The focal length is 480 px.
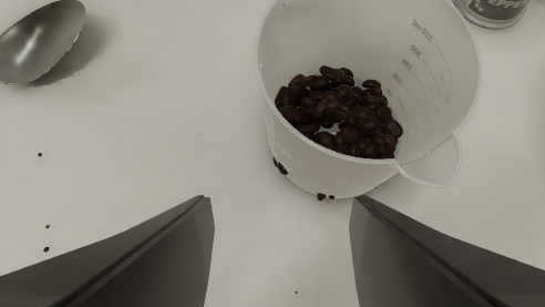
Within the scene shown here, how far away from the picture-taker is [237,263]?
22.8cm

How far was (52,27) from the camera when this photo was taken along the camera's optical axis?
0.251 meters

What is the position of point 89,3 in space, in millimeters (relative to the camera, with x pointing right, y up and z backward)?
(-104, 85, -271)

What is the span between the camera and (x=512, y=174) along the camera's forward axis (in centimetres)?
24.8

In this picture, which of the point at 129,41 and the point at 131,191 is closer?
the point at 131,191

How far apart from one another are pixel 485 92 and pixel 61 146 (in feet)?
0.747

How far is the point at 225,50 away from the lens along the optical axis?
0.868 ft

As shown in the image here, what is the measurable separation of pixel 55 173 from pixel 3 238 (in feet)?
0.120

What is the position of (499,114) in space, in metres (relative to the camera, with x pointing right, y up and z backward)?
(0.124, 0.021, -0.259)

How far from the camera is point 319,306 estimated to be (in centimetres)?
22.3

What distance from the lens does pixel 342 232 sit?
0.234 metres

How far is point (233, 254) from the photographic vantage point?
229 mm

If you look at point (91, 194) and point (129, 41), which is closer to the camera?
point (91, 194)

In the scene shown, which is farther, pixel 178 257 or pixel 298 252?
pixel 298 252

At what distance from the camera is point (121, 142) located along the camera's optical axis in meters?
0.245

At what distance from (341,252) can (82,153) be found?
13.7 cm

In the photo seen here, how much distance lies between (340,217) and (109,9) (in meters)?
0.173
